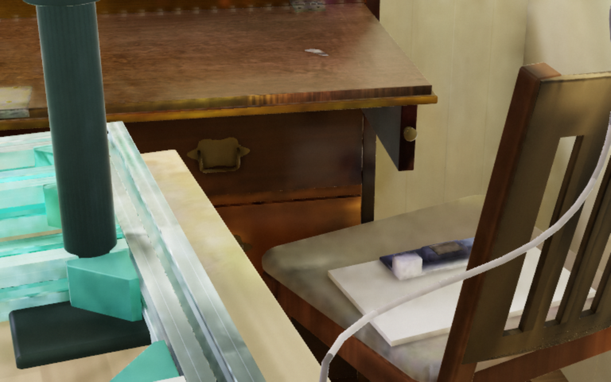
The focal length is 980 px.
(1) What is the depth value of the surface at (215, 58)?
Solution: 45.0 in.
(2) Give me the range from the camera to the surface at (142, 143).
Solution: 54.3 in.
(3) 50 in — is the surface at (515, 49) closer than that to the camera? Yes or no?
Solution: No.
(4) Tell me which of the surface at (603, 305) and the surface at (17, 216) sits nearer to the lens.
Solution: The surface at (17, 216).
